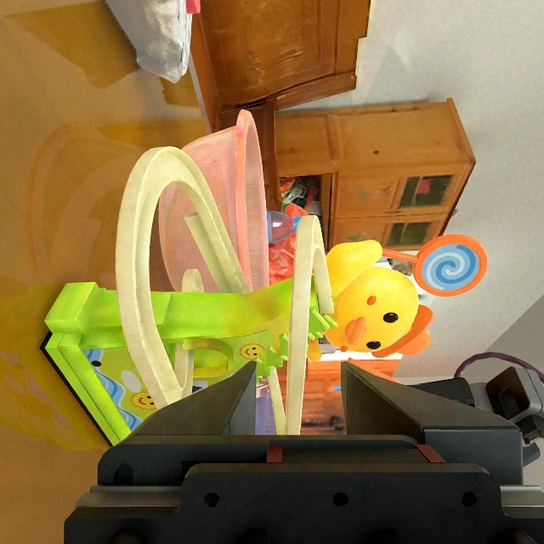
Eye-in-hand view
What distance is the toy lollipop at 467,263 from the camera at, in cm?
Roughly 23.8 centimetres from the viewpoint.
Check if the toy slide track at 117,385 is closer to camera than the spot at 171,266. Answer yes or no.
yes
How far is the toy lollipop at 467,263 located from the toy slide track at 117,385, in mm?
approx 225 millimetres
